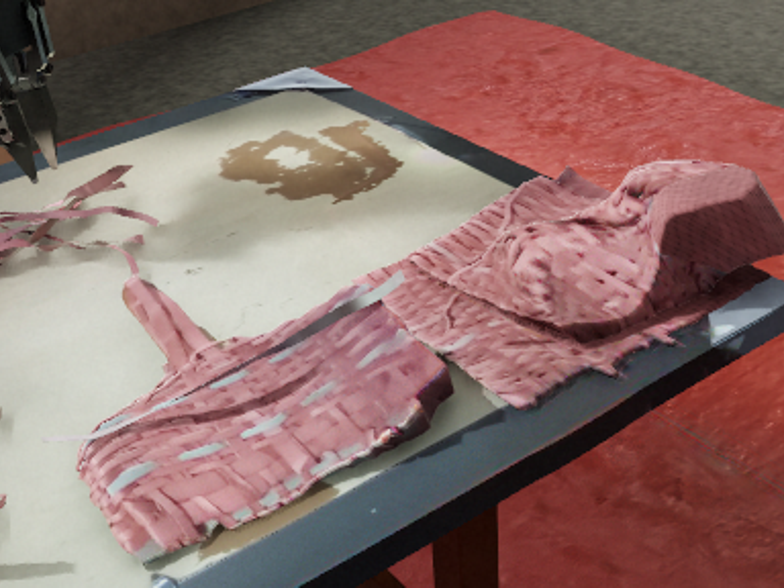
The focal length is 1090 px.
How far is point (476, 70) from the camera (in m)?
2.519
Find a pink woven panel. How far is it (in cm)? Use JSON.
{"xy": [254, 464], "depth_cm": 59.8}
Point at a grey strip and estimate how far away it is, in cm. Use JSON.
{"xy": [390, 284], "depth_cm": 65.9}
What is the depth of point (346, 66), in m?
2.596
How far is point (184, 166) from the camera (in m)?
0.961
